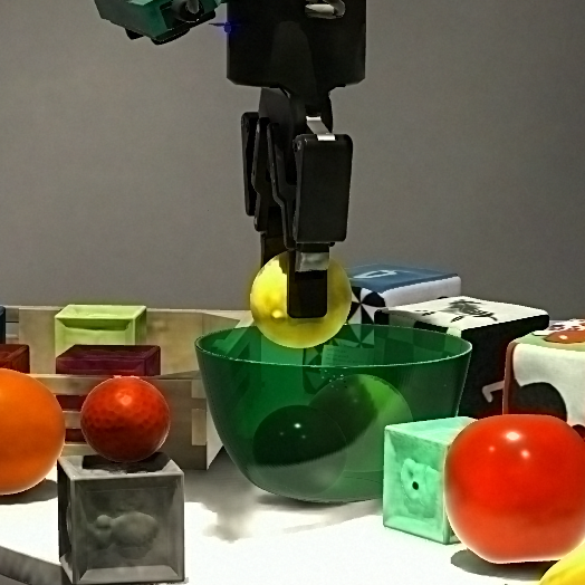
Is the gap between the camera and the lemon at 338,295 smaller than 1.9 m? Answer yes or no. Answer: Yes.
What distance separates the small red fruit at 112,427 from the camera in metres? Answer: Roughly 1.34 m.
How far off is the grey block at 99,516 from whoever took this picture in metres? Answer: Roughly 1.33 m.
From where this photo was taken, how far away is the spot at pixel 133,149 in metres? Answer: Roughly 2.26 m.
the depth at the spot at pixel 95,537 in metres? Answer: Roughly 1.33 m.
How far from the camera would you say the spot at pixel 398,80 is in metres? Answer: Roughly 2.34 m.
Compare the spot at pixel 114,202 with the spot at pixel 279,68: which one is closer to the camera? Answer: The spot at pixel 279,68.
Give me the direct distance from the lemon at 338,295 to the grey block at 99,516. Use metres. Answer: Roughly 0.25 m.
